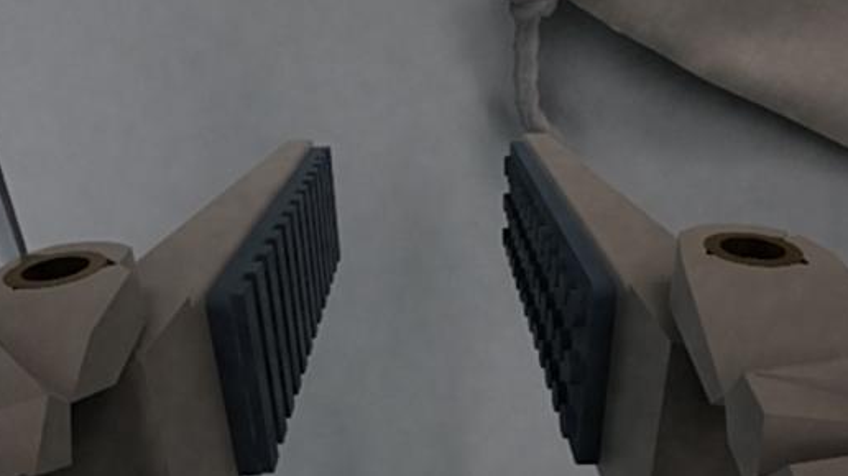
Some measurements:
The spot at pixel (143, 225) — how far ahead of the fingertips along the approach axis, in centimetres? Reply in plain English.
The remaining forward travel before the fingers are even with the spot at pixel (143, 225) is 12.9 cm.
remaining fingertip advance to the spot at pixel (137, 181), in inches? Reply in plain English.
Along where the gripper points, the separation between its tips and the spot at pixel (137, 181) is 5.1 in.
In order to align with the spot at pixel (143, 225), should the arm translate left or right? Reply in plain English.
The lateral correction needed for the spot at pixel (143, 225) is to the left.
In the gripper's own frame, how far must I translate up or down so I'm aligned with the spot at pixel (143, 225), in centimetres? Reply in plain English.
For the arm to point straight at the spot at pixel (143, 225), its up/down shift in the gripper's own frame is 5.0 cm down.
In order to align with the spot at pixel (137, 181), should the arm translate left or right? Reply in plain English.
In the photo, the spot at pixel (137, 181) is found to the left of the gripper.
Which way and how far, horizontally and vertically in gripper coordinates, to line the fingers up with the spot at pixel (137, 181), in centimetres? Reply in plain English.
To center the spot at pixel (137, 181) on the tool axis, the gripper moves 10.5 cm left and 3.3 cm down.
